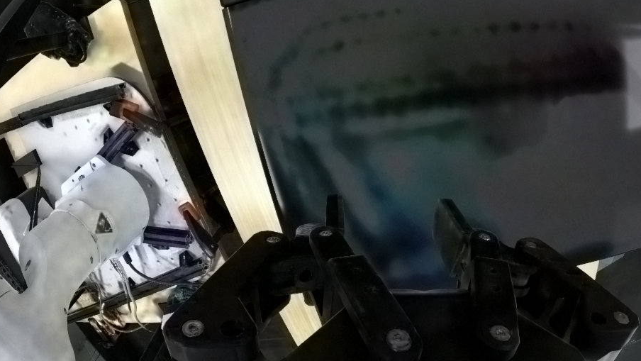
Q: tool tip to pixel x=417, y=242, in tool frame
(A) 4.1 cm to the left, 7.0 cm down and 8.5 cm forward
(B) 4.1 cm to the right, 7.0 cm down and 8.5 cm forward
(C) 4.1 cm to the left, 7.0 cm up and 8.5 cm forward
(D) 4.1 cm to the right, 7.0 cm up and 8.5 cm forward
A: B
